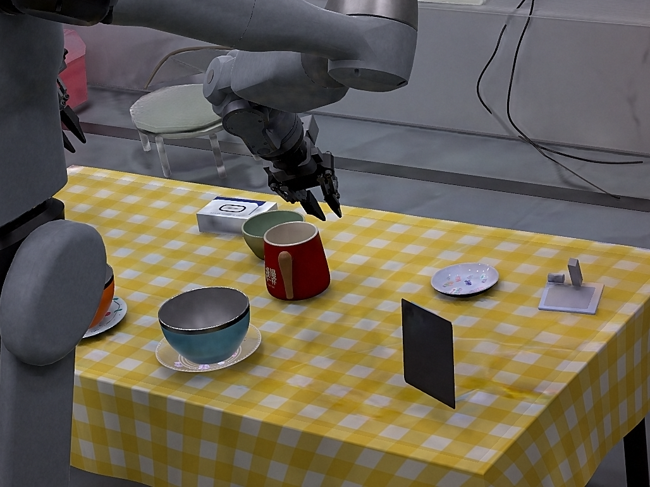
A gripper closing on the blue steel bowl at (188, 319) needs an opening of about 0.12 m.
The real-world width of the red mug is close to 0.09 m.
Comparing how far the thin black slab and the small white patterned plate at (465, 274) are from the camera, the farther is the small white patterned plate.
